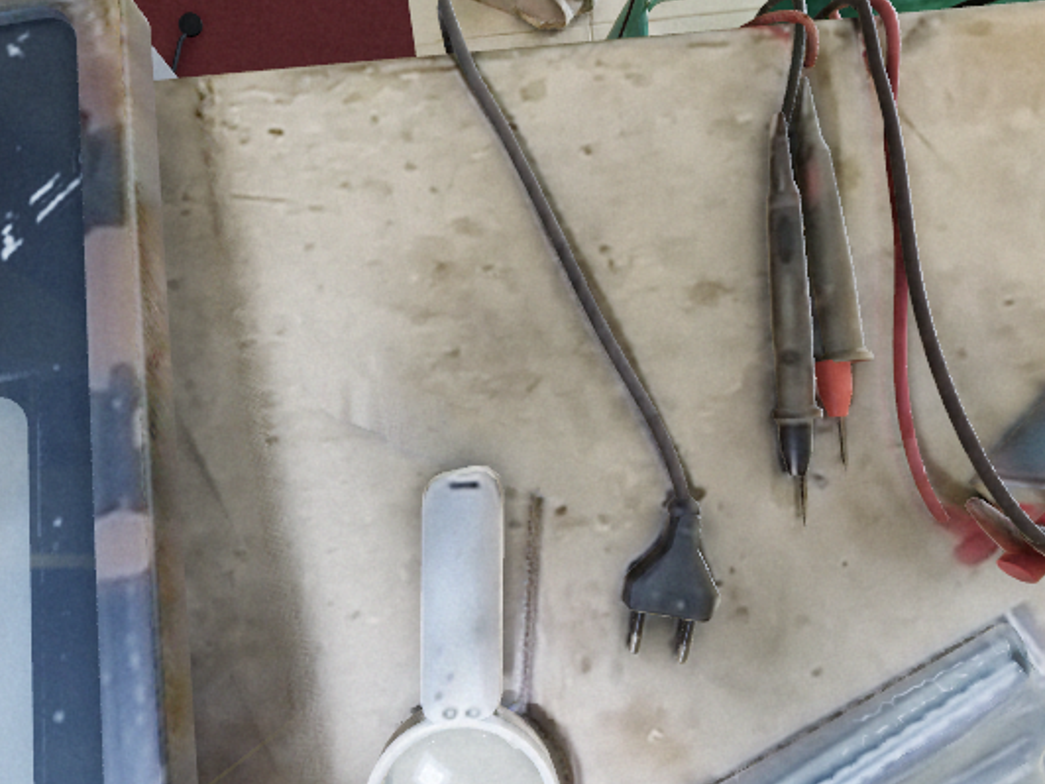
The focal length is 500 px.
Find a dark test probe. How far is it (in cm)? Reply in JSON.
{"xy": [798, 393], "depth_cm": 18.5}
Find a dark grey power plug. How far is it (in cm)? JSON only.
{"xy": [670, 574], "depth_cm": 18.2}
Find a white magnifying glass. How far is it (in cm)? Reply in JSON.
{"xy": [456, 783], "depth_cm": 17.9}
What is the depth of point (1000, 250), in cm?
19.7
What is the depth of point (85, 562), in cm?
13.4
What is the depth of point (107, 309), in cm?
14.2
